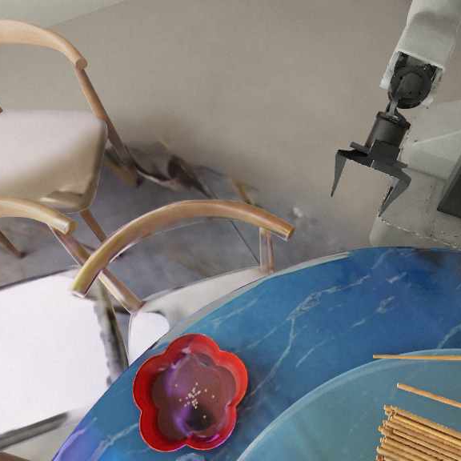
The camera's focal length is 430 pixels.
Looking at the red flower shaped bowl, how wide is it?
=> Looks like 182 millimeters.
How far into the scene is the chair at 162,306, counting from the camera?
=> Looks like 1150 millimeters.
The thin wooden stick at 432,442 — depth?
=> Roughly 643 millimeters.
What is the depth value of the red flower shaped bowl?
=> I'd estimate 728 millimeters.
